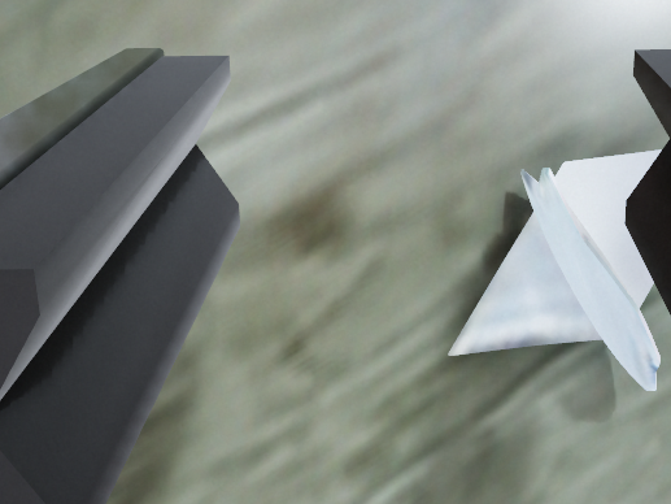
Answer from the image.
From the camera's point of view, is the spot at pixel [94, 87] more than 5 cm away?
Yes

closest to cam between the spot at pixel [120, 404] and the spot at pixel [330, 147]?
The spot at pixel [120, 404]

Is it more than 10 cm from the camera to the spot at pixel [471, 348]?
Yes

